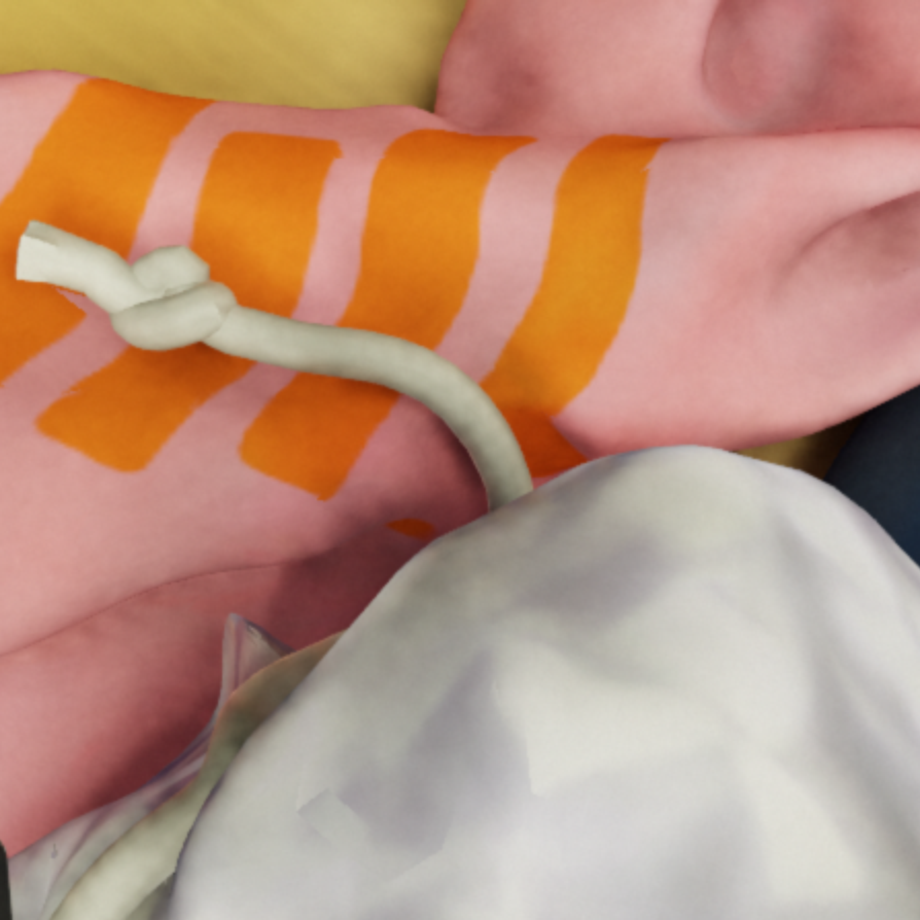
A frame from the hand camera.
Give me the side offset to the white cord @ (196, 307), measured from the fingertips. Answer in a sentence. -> Centering the tool tip on the white cord @ (196, 307) calls for a sideways translation of 2.0 in left.
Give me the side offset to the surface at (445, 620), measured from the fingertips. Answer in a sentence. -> Centering the tool tip on the surface at (445, 620) calls for a sideways translation of 0.6 in left.
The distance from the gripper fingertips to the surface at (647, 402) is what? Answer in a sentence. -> Measured at the fingertips, my distance to the surface at (647, 402) is 3.2 in.
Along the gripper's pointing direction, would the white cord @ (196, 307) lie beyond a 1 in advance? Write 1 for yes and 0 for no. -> 1
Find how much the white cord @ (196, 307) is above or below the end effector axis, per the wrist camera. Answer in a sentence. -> The gripper-frame vertical offset from the gripper line to the white cord @ (196, 307) comes out to 1.7 in up.
